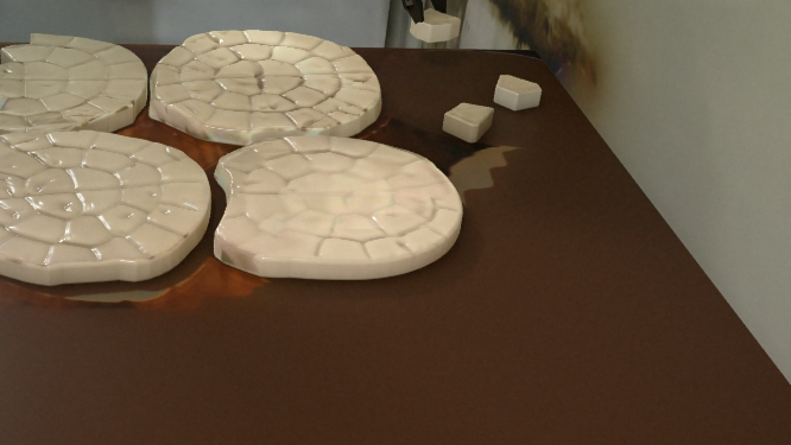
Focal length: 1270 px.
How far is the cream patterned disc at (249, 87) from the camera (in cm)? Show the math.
True span: about 26.8 cm
Edge pixels: (149, 87), (379, 87)
Span in pixels = 379 - 149 = 230 px
Distance = focal length * true span / span in pixels = 1270 * 26.8 / 230 = 148.0 cm
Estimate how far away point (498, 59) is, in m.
1.665
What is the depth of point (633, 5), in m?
1.468
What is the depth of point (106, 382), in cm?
102.0
